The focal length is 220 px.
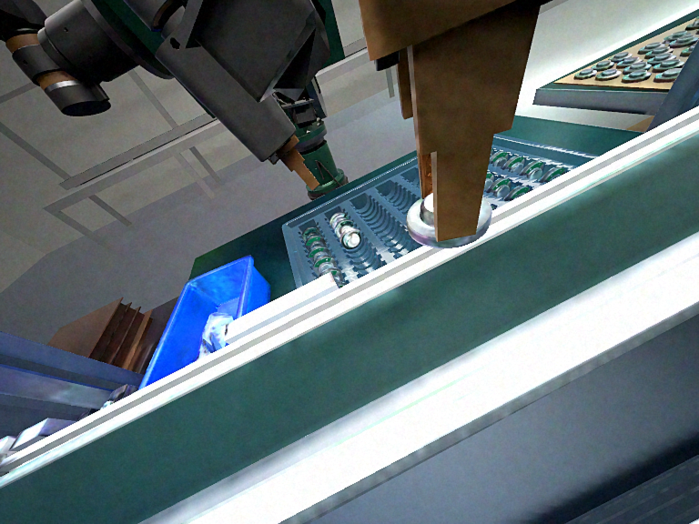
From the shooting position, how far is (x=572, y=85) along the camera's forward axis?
446 millimetres

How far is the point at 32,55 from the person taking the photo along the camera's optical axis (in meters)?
0.390

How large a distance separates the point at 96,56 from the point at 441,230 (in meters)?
0.690

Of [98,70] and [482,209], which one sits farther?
[98,70]

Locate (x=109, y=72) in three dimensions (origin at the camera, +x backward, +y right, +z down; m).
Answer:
(-0.423, -0.469, -0.371)

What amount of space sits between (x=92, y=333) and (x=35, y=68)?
2.022 feet

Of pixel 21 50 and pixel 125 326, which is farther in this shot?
pixel 125 326

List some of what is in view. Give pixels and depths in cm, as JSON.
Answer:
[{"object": "beige cardboard sheet", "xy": [567, 81], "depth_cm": 45.7}]

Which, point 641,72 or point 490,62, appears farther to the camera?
point 641,72

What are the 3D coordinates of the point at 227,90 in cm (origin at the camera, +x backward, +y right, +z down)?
(-16.0, -9.1, -12.7)

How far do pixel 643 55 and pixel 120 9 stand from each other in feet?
3.068

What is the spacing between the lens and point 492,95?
1.82 inches

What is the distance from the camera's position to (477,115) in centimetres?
4.9

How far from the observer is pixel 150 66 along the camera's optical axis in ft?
1.304

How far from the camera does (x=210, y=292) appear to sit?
314 mm

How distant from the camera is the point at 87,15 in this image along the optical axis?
358mm

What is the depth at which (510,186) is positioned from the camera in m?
0.270

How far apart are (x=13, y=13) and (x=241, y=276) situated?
1.989 ft
